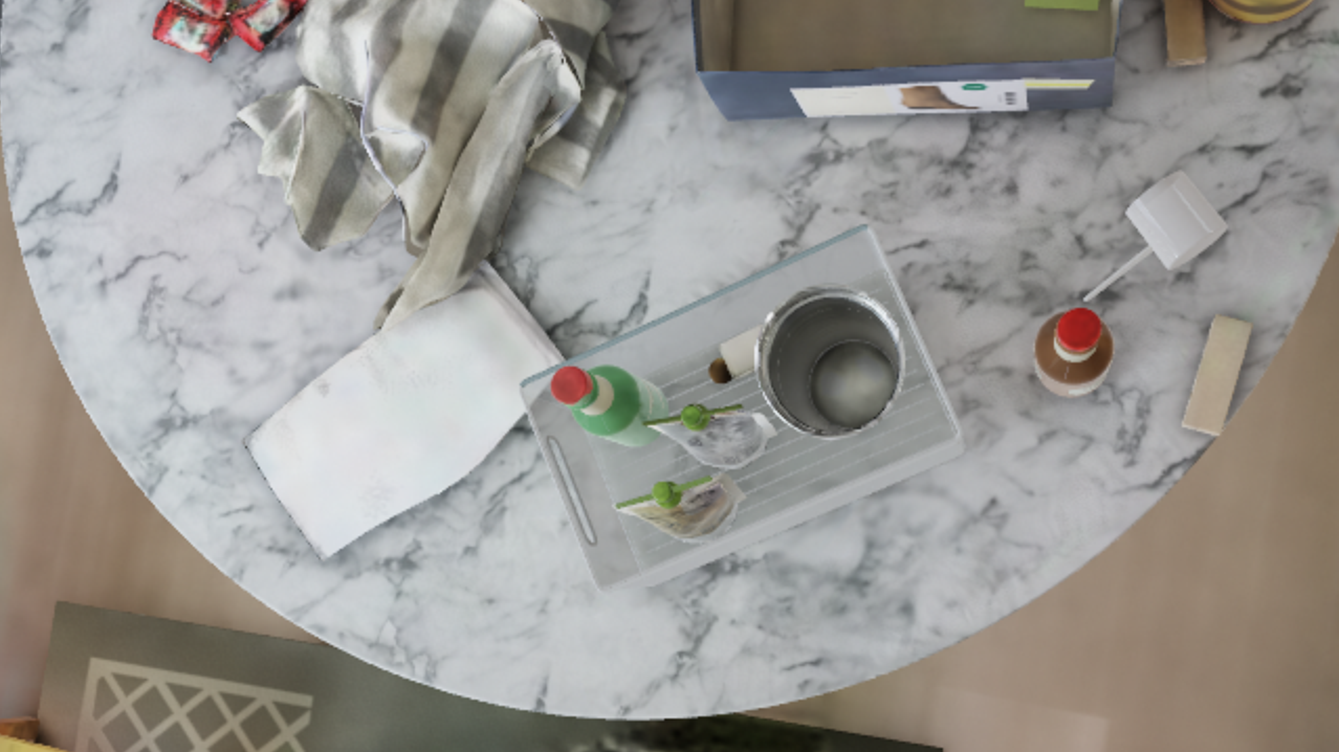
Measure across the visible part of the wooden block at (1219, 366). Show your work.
Real size: about 7.7 cm
Edge pixels: (1200, 431), (1234, 318)
Size in pixels = sqrt((1234 - 1200)^2 + (431 - 318)^2) = 118 px
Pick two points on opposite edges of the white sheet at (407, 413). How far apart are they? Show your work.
Real size: about 23.6 cm
Edge pixels: (283, 507), (534, 319)
Size in pixels = sqrt((534 - 283)^2 + (507 - 319)^2) = 314 px
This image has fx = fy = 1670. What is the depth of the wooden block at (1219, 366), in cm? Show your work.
Distance = focal length * real size / size in pixels = 1670 * 7.7 / 118 = 109.0 cm
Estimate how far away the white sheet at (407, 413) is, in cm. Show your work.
Distance = focal length * real size / size in pixels = 1670 * 23.6 / 314 = 125.5 cm
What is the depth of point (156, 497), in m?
1.285
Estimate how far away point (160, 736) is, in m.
2.073
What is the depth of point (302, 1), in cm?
128.4
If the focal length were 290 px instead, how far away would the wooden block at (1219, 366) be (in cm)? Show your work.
Distance = focal length * real size / size in pixels = 290 * 7.7 / 118 = 18.9 cm
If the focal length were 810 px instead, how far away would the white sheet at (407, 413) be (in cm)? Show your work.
Distance = focal length * real size / size in pixels = 810 * 23.6 / 314 = 60.9 cm
